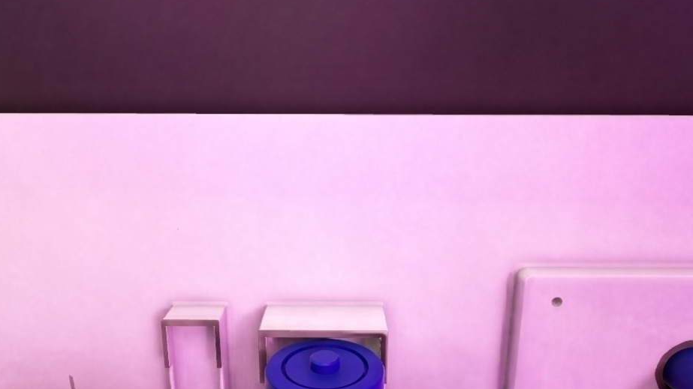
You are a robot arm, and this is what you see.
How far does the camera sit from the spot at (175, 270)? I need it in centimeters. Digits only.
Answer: 17.1
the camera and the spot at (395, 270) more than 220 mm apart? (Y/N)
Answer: N
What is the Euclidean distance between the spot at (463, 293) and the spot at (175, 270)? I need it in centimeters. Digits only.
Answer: 9.5
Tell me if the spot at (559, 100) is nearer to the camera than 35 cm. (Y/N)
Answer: Y
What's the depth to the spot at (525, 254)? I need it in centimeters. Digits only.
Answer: 17.2
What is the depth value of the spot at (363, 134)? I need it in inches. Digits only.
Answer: 6.4
